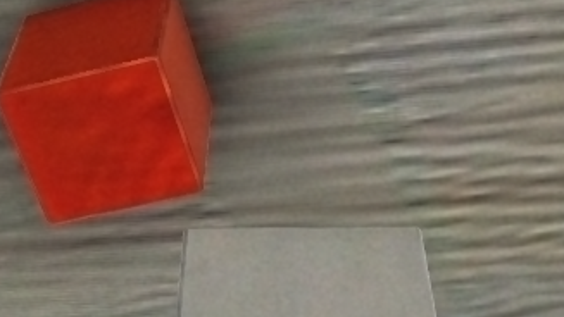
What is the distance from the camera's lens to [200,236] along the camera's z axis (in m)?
0.150

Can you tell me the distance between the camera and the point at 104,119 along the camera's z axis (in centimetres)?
21.2

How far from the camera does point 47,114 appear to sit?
8.31 inches

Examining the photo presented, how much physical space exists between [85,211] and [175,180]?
0.69 inches

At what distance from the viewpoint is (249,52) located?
0.239 meters

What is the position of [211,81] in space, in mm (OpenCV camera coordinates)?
(-14, -15, 243)

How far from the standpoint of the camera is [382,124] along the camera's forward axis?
24.8 cm

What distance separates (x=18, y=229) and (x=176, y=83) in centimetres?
6.6

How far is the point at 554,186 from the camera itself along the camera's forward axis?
25.6cm

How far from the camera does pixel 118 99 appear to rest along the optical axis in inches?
8.25

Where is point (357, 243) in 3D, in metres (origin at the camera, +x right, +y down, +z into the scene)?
(0.009, 0.010, 0.149)

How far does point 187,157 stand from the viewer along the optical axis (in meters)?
0.216

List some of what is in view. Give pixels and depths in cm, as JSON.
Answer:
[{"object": "red cube", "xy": [97, 99], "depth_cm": 20.9}]

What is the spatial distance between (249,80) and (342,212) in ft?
0.120
